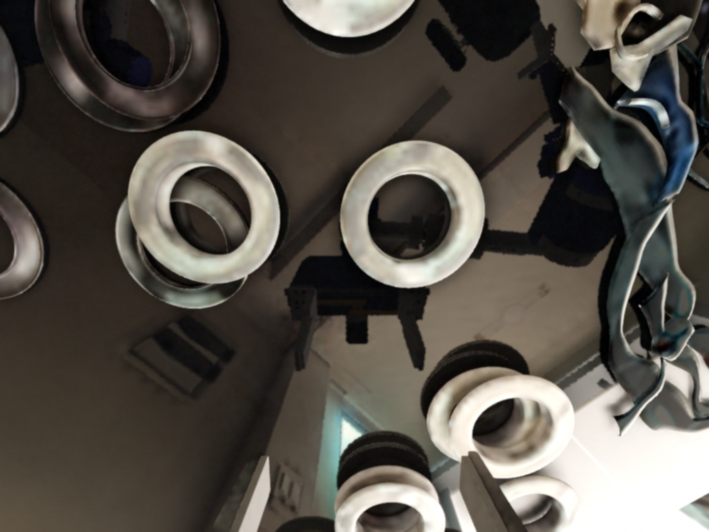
How much should the end effector move right or left, up or down, and forward or back to get to the point at x=329, y=203? In millimetres, please.
left by 17 / up by 118 / forward by 27
In gripper-forward terms, how far away is the white ring located at x=460, y=436 from the tips? In millimetres, please. Leave out the unit.
22
does the point at x=208, y=261 fall within 240 mm of gripper tips
(Y/N)
Y
Wrist camera view: which way, up or down, to aim the gripper at the point at x=205, y=179?
up
The white ring located at x=460, y=436, left or right of the fingertips, and how much? In millimetres, please.
right by 51
